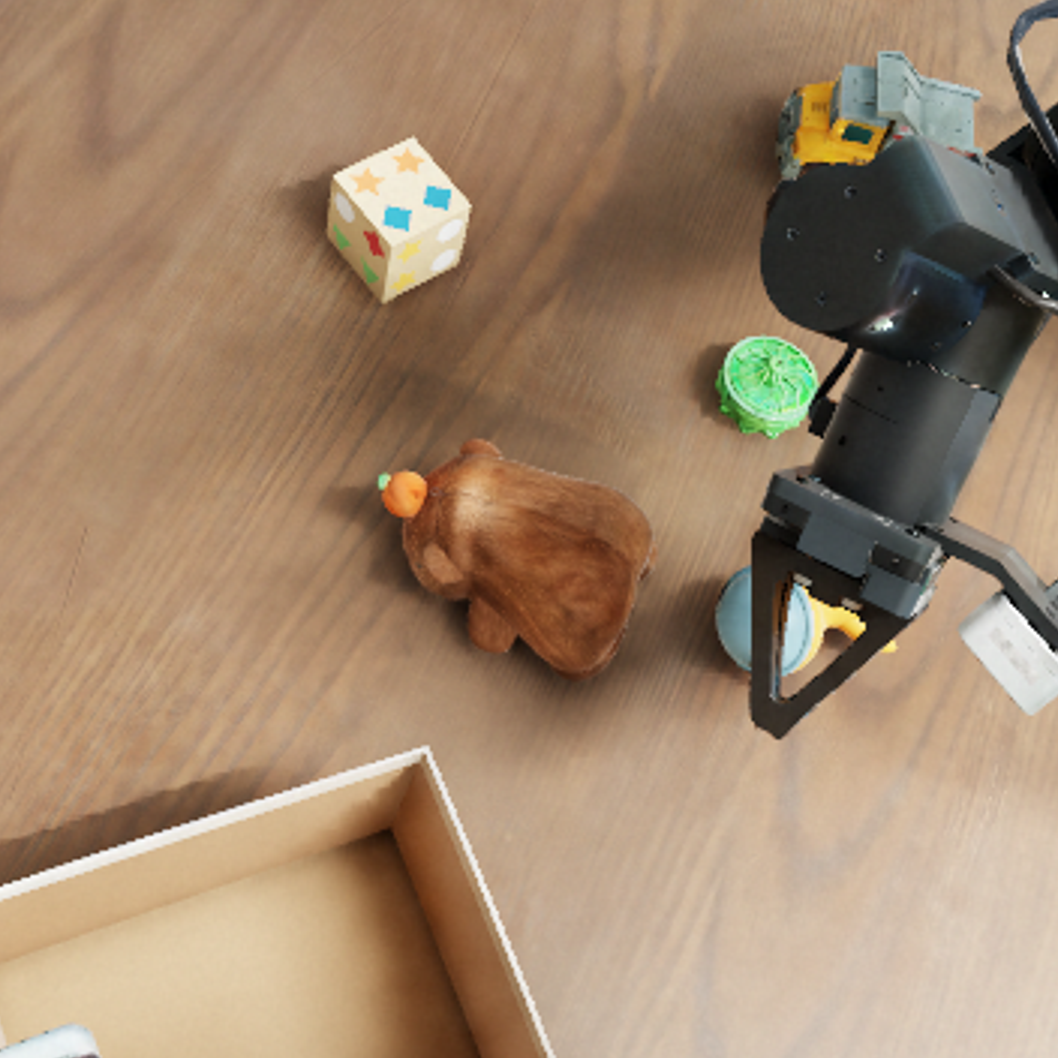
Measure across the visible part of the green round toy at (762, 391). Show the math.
Actual size ≈ 5.3 cm
Edge pixels: (742, 432), (787, 342)
Apparent size = √((787 − 742)² + (432 − 342)²) = 101 px
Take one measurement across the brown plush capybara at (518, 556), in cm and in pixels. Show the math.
Actual size ≈ 12.4 cm
Edge pixels: (385, 507), (636, 601)
Apparent size = √((636 − 385)² + (601 − 507)²) = 268 px
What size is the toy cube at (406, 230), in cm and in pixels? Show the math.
Actual size ≈ 7.1 cm
Edge pixels: (354, 165), (440, 273)
Apparent size = √((440 − 354)² + (273 − 165)²) = 138 px
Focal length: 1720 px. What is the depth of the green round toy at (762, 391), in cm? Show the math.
Distance = focal length × actual size / apparent size = 1720 × 5.3 / 101 = 90.3 cm
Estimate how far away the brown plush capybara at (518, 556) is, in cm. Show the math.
Distance = focal length × actual size / apparent size = 1720 × 12.4 / 268 = 79.6 cm
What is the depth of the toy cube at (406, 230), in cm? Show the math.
Distance = focal length × actual size / apparent size = 1720 × 7.1 / 138 = 88.5 cm
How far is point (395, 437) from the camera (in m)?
0.850
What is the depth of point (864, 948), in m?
0.793
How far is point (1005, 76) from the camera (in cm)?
105.5
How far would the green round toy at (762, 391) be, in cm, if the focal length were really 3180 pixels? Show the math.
Distance = focal length × actual size / apparent size = 3180 × 5.3 / 101 = 166.9 cm
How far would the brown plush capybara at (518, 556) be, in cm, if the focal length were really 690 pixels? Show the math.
Distance = focal length × actual size / apparent size = 690 × 12.4 / 268 = 31.9 cm
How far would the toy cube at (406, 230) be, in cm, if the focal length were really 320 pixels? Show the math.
Distance = focal length × actual size / apparent size = 320 × 7.1 / 138 = 16.5 cm
